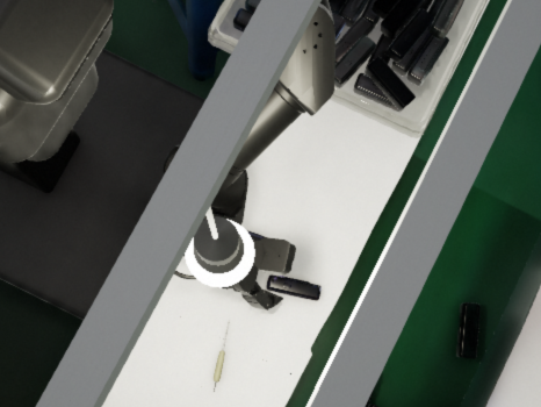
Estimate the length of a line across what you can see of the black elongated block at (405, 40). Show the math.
Physical span ≈ 10.0 cm
Edges: (391, 58), (428, 12)
Span in the image = √((428 − 391)² + (58 − 12)²) = 59 px
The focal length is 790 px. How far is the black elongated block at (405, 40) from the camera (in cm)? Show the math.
Distance from the camera = focal length × physical span ÷ span in the image = 790 × 10.0 ÷ 59 = 133.9 cm
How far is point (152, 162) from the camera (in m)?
1.803
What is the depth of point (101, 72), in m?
1.823
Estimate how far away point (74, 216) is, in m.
1.773
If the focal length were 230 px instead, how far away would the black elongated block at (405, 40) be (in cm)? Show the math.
Distance from the camera = focal length × physical span ÷ span in the image = 230 × 10.0 ÷ 59 = 39.0 cm
